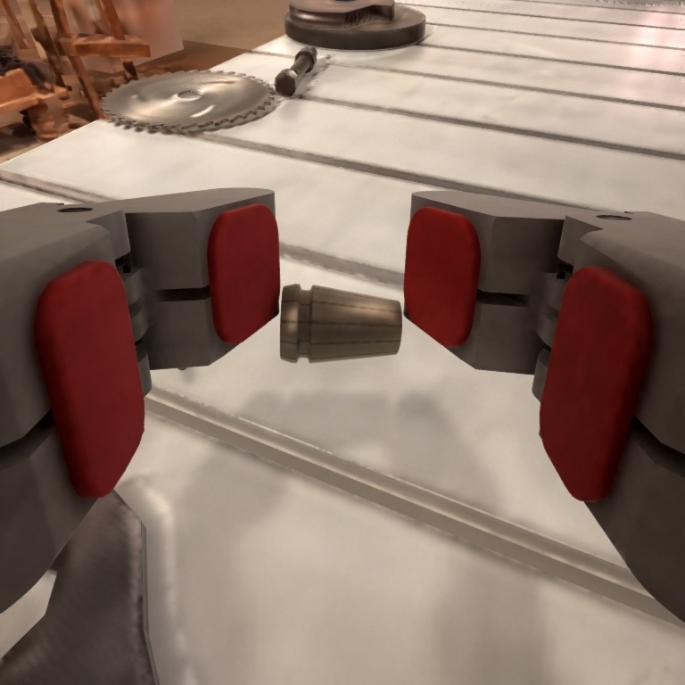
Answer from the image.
The additional distance from the camera to the silver saw blade seen at <235, 92>, beyond the surface at <560, 293>, is 25.2 cm.
A string stretched from the silver saw blade seen at <235, 92> to the small collet seen at <378, 324> would measure 28.5 cm.
The dark bolt seen at <289, 87> is at a depth of 34.2 cm.
The z-distance from the camera to the dark round disc seen at <377, 37> is 43.5 cm.
From the viewpoint of this photo, the small collet seen at <378, 324> is 13.3 cm away.
From where the picture was taken, the surface at <223, 97> is about 33.5 cm away.
From the camera's viewpoint, the farther of the surface at <325, 12> and the surface at <95, 377> is the surface at <325, 12>.
Measured point to point, the dark bolt seen at <289, 87> and the dark round disc seen at <377, 37> are 14.9 cm apart.
